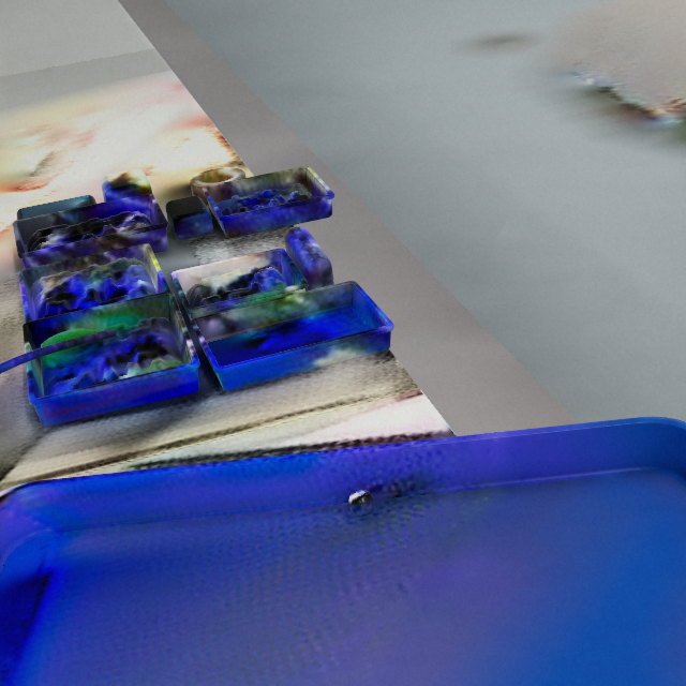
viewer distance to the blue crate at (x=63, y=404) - 0.87 m
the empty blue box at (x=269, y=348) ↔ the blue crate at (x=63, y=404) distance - 0.16 m
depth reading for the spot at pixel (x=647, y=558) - 0.66 m
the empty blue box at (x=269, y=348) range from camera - 0.94 m
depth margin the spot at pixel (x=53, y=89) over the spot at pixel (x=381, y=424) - 0.96 m
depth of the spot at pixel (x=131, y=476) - 0.74 m
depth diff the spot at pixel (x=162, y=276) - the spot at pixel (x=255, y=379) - 0.16 m
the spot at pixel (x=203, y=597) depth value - 0.68 m
